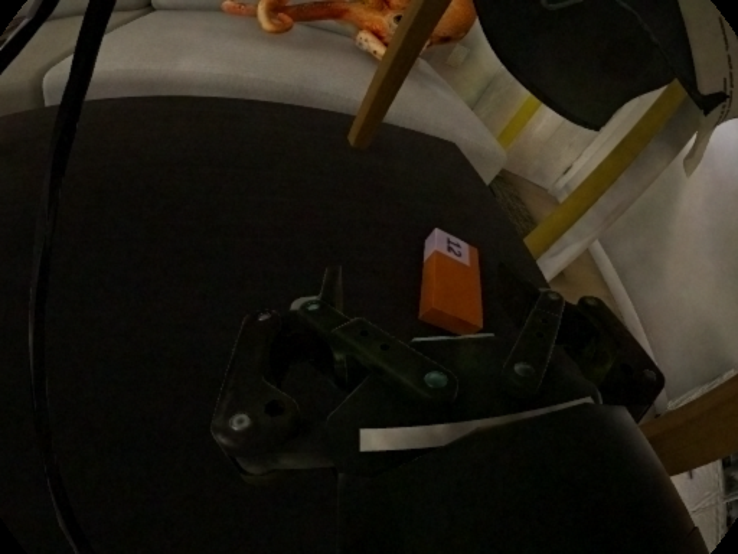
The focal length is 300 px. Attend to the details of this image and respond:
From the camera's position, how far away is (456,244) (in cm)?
28.8

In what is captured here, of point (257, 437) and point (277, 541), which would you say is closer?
point (257, 437)

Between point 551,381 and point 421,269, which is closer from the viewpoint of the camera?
point 551,381

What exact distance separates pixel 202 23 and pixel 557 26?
2.555 ft

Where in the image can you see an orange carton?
(463, 312)

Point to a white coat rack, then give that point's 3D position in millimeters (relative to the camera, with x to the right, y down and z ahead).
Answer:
[669,134], at (371, -175, 211)

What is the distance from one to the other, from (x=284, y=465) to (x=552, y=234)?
79.4 cm

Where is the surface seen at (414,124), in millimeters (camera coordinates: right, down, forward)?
(88, -296, 535)

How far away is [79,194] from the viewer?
17.3cm

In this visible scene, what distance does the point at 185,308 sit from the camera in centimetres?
17.3

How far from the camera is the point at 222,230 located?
218mm

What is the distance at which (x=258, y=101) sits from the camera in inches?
13.68

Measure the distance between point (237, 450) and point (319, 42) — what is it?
33.04 inches

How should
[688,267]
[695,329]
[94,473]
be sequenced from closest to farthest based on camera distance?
1. [94,473]
2. [695,329]
3. [688,267]

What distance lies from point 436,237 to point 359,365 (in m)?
0.20

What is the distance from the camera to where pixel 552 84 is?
375 mm

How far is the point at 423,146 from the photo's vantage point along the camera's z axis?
446 millimetres

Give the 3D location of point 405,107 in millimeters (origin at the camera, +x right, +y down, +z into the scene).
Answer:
(71, -329, 524)

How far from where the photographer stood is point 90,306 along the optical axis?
0.460ft
